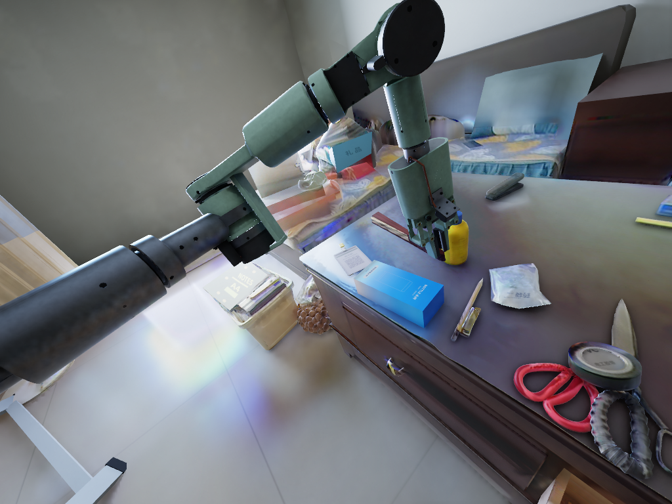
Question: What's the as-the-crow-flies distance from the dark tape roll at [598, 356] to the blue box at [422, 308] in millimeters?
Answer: 233 millimeters

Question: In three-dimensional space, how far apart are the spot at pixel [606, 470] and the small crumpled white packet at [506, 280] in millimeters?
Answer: 274 millimeters

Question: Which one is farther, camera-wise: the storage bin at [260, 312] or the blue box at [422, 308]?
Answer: The storage bin

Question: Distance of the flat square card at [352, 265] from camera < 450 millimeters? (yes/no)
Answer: No

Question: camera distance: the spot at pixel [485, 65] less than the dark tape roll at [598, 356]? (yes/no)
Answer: No

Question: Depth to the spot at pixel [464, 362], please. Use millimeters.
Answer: 394 millimeters

